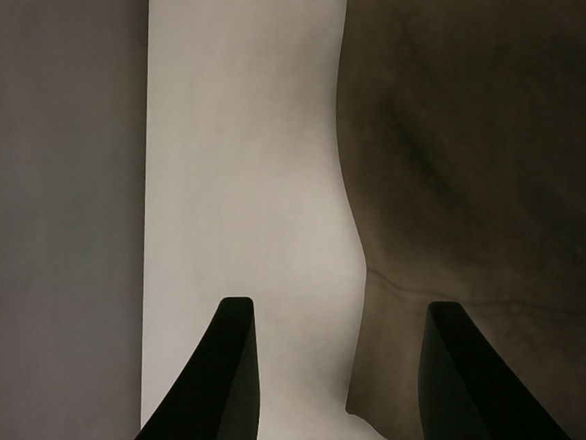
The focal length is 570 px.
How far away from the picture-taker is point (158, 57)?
0.582 feet

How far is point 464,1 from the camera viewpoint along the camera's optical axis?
0.437ft

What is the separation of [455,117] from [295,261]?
0.063 metres

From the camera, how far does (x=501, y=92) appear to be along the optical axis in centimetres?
13.4

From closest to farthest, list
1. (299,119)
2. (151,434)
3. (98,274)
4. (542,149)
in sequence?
(151,434) < (542,149) < (299,119) < (98,274)

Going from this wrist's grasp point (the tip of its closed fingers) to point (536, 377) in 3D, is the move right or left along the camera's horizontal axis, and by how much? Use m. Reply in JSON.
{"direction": "right", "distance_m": 0.050}

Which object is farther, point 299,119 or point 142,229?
point 142,229

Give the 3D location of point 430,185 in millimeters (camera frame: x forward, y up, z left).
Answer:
(143, 9, -34)

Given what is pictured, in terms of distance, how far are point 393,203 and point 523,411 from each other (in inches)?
2.95

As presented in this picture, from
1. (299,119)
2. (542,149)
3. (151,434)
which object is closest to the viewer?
(151,434)

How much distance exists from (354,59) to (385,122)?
1.8cm

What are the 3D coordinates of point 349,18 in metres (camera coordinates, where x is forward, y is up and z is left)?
(0.149, 0.052, -0.015)

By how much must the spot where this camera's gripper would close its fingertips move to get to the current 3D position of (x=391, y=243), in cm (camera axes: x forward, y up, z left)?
(3.6, 1.6, -1.5)

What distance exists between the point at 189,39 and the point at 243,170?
42mm

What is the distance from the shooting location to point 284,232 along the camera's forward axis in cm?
17.1

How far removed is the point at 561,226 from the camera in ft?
0.428

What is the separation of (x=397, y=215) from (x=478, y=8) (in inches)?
2.05

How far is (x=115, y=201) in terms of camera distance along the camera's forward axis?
0.190 metres

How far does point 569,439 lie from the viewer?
6.6cm

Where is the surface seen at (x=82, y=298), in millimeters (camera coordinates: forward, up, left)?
(183, -25, 66)

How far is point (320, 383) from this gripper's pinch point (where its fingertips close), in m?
0.075

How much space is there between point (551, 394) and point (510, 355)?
0.013 m

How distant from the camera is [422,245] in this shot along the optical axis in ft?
0.452

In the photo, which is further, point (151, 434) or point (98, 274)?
point (98, 274)

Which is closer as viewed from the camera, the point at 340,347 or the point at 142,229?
the point at 340,347

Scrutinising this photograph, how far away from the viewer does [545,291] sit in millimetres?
131

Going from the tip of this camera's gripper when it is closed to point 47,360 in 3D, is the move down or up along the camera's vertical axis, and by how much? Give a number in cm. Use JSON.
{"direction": "down", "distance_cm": 2.0}
